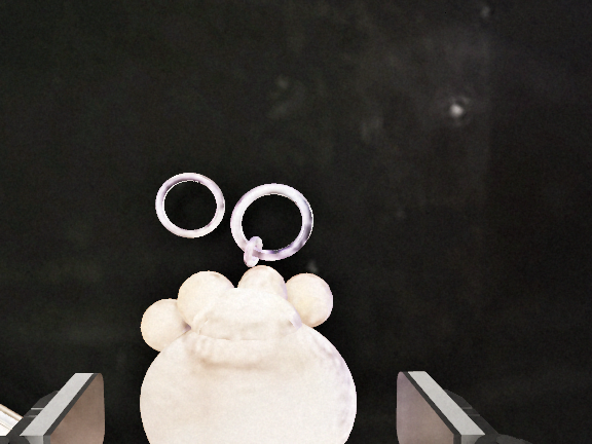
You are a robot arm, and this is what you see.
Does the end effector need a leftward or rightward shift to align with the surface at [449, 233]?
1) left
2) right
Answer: 2)
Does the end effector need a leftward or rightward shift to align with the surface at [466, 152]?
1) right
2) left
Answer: 1)
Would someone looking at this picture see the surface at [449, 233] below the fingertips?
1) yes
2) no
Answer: 2)
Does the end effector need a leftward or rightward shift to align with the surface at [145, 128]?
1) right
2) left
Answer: 2)
